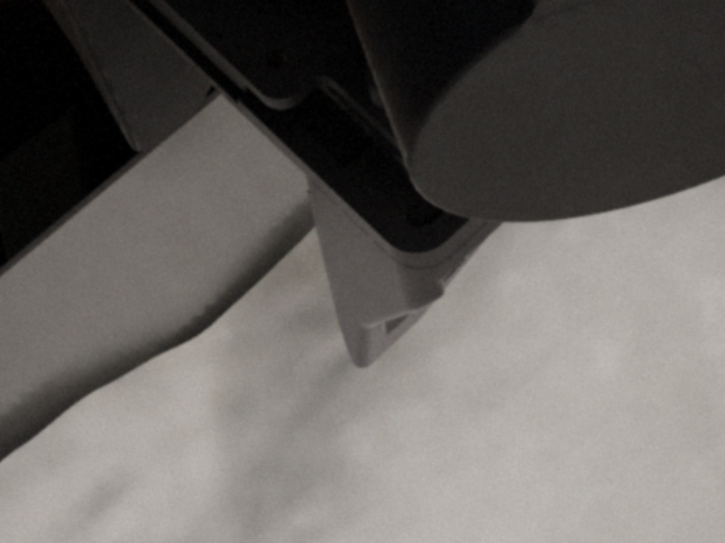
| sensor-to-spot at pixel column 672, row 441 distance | 548 mm |
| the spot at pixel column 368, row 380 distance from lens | 556 mm |
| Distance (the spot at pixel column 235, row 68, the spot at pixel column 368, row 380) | 110 mm |
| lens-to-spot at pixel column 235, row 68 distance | 456 mm |
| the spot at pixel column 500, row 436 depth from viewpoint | 550 mm |
